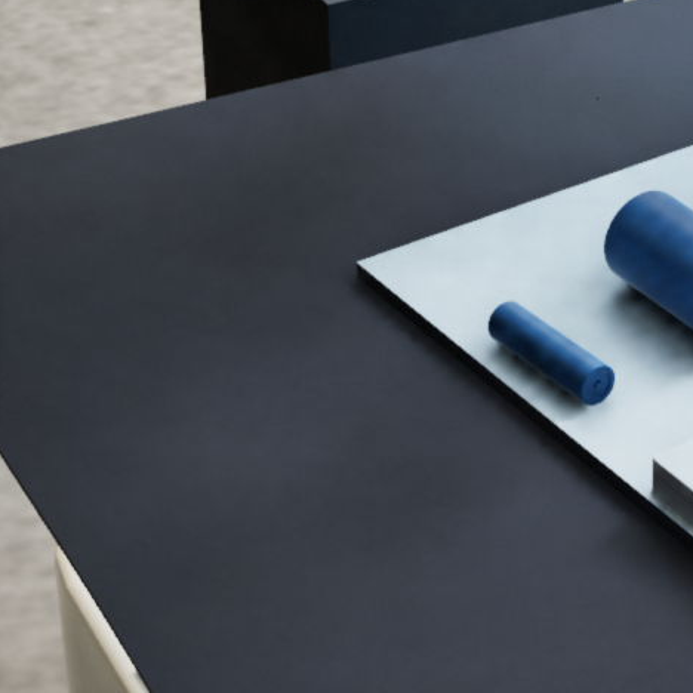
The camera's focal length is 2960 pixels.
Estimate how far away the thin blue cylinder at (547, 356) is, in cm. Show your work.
Actual size ~ 1.4 cm
Opposite edges: (539, 370), (563, 334)
Size in pixels = sqrt((563 - 539)**2 + (370 - 334)**2) = 43 px
Distance from the camera = focal length * actual size / size in pixels = 2960 * 1.4 / 43 = 96.4 cm
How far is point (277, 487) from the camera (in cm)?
91.7
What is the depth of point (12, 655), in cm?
218.6
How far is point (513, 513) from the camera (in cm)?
90.6
